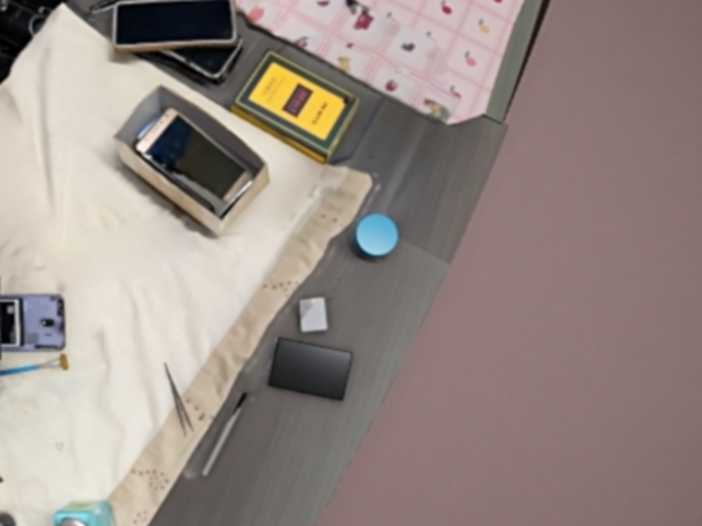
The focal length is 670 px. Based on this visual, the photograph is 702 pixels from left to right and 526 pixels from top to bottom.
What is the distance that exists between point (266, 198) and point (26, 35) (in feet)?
1.850

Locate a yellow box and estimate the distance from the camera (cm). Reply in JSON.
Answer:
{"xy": [320, 111], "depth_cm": 90.4}

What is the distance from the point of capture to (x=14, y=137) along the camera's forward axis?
0.863 meters

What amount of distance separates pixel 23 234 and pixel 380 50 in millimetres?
586

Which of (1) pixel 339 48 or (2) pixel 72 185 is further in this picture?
(1) pixel 339 48

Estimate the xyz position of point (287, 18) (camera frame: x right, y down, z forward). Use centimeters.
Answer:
(-9.4, -36.5, 95.2)

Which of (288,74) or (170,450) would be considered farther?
(288,74)

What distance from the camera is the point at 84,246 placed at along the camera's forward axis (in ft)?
2.806

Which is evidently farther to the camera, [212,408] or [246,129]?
[246,129]

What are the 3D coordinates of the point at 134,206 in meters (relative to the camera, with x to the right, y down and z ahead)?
(-0.294, -0.073, 0.876)

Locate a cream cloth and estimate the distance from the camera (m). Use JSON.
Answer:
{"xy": [116, 276], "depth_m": 0.856}

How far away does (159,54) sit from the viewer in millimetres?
898

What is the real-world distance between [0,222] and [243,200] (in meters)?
0.352

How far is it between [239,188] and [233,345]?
206 mm

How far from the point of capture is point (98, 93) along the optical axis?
89.4 cm

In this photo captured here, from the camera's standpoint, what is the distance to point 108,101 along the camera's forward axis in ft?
2.935

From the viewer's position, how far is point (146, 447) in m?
0.824

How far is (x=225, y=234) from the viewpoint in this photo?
889 millimetres

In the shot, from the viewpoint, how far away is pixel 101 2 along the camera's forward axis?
0.910 meters
